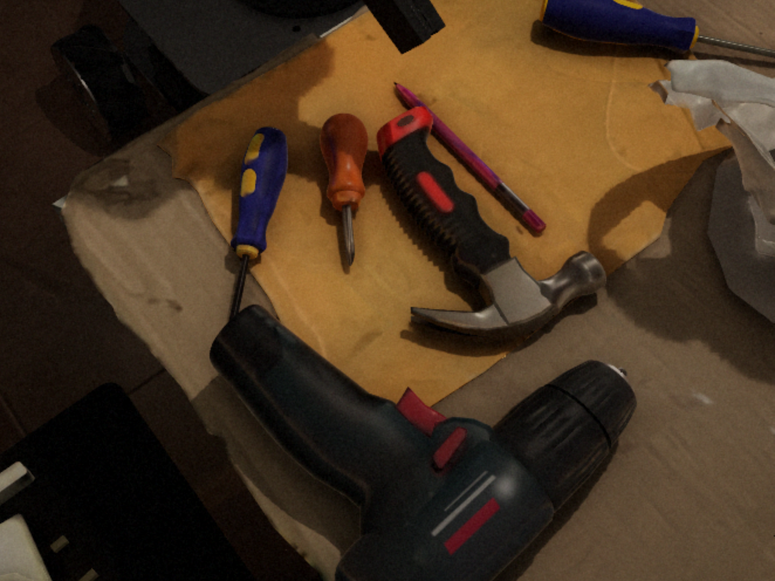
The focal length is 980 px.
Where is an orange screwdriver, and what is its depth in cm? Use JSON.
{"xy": [350, 139], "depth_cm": 60.2}
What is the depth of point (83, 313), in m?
1.53
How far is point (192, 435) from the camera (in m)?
1.42
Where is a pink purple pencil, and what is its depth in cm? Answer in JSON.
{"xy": [493, 183], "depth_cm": 60.6}
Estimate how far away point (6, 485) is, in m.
0.66
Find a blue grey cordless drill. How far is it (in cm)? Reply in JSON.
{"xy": [403, 484], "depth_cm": 48.0}
